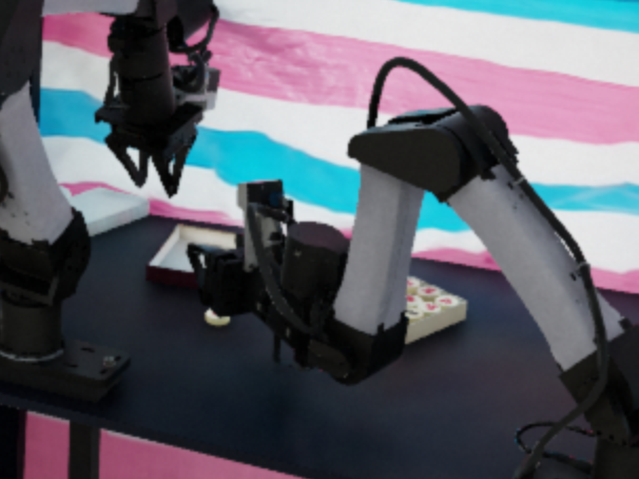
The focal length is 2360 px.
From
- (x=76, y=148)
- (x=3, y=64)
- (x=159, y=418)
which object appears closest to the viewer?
(x=3, y=64)

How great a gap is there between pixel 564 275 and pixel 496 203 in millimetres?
91

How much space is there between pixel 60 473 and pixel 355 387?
2.327 ft

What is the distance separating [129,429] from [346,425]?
0.22 meters

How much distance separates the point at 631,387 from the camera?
2148 mm

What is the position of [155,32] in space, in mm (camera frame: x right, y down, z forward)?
(-168, -211, 2400)

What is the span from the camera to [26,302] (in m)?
2.35

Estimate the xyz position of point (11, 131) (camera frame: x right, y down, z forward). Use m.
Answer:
(-0.291, -0.102, 2.225)

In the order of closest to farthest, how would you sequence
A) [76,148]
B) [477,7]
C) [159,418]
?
[159,418] < [477,7] < [76,148]

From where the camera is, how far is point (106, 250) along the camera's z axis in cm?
269.7

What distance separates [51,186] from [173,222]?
482mm

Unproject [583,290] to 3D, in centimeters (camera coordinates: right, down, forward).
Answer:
(24.4, 4.7, 218.1)

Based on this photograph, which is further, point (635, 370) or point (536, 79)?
point (536, 79)

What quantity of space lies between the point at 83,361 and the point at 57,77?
1.745 feet

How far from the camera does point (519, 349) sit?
253.6cm

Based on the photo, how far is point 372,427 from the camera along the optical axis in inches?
92.59

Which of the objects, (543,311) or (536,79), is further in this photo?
(536,79)

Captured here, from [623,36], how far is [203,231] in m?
0.54

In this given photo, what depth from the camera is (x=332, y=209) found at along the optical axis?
107.44 inches

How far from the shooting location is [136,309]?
100.82 inches

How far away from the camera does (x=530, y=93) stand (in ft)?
8.50

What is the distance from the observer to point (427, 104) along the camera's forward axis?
2.63 metres
